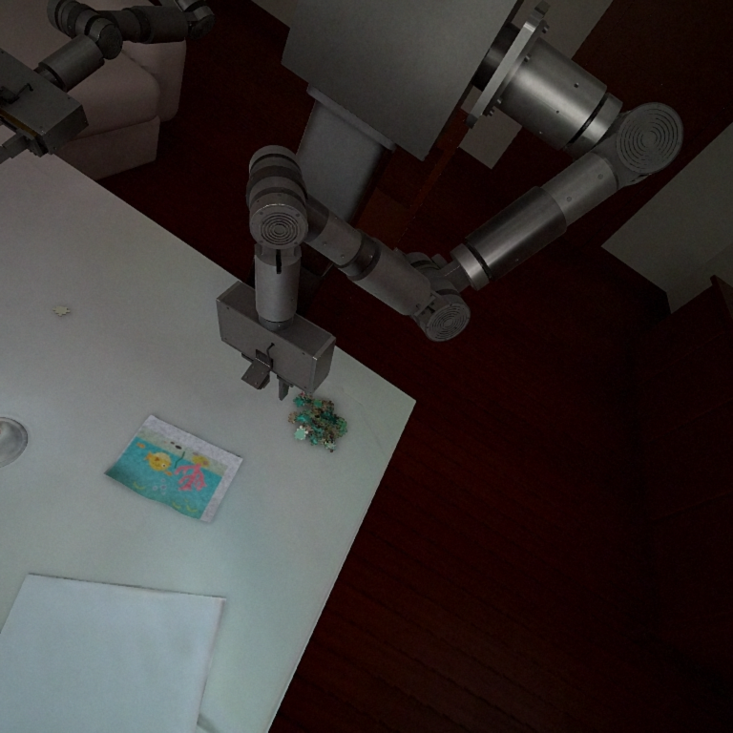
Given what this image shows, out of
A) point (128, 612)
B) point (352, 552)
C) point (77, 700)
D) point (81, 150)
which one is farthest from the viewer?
point (81, 150)

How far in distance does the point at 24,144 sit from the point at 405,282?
0.62 meters

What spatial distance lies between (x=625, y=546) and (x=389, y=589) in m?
1.20

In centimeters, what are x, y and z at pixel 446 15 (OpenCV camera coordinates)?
(10.7, -46.9, 61.4)

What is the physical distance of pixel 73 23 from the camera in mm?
750

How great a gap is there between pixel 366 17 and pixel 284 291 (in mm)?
444

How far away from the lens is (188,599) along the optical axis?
1.769 feet

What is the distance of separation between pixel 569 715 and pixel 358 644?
753mm

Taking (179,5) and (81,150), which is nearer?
(179,5)

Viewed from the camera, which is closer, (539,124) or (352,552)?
(539,124)

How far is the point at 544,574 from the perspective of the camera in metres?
1.73

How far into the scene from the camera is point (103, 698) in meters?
0.46

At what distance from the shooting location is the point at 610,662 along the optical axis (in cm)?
163.3

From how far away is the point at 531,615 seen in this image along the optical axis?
1.60 metres

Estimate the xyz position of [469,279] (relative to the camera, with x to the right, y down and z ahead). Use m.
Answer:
(0.158, -0.134, 0.706)

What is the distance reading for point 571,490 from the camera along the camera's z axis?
2.06 m

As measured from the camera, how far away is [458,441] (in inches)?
75.76
